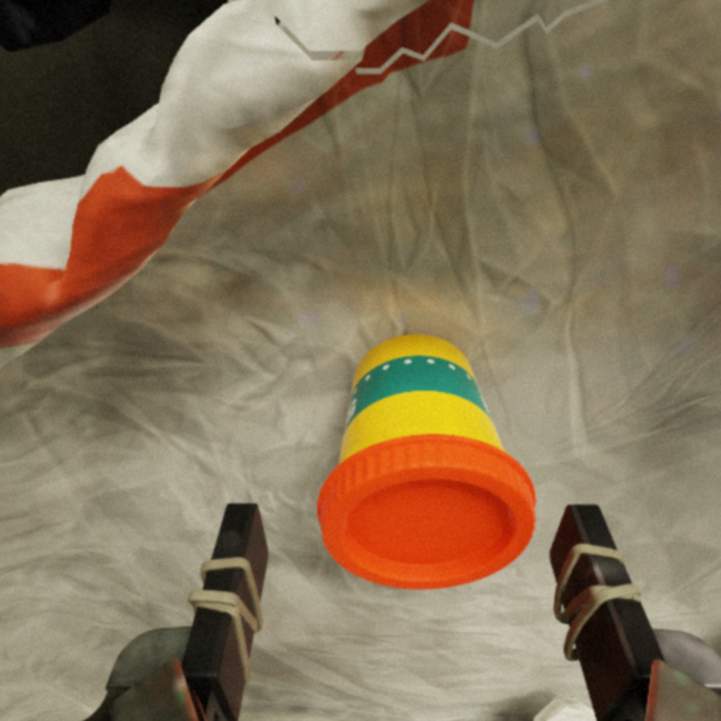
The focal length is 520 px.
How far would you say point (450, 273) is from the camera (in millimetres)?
139

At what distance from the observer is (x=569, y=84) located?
0.108m

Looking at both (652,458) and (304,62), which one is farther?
(652,458)

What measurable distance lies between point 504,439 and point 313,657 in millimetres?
186

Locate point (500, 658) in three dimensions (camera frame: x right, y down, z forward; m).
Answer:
(0.076, 0.163, 0.281)

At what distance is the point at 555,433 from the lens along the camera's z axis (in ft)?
0.575

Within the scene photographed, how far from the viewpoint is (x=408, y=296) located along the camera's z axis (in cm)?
14.4

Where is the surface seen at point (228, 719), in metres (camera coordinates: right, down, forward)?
(-0.025, 0.069, 0.099)

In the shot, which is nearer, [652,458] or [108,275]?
[108,275]

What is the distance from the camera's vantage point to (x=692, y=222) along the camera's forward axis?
13.0cm

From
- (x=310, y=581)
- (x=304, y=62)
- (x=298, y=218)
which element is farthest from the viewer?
(x=310, y=581)

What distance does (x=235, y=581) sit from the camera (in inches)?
4.05

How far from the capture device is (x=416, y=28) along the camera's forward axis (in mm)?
91

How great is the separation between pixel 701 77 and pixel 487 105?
0.144 ft

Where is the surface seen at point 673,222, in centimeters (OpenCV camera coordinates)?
(7.8, -3.4, 13.0)

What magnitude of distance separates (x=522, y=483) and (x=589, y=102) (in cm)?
8.3

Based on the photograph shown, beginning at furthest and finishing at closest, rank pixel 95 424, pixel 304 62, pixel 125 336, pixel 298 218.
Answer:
pixel 95 424, pixel 125 336, pixel 298 218, pixel 304 62

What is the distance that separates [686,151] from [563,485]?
11.9 centimetres

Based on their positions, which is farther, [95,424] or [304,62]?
[95,424]

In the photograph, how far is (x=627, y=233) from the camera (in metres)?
0.132

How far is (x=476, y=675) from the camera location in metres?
0.295

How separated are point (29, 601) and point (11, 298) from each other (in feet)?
0.658

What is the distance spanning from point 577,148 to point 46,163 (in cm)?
136.9
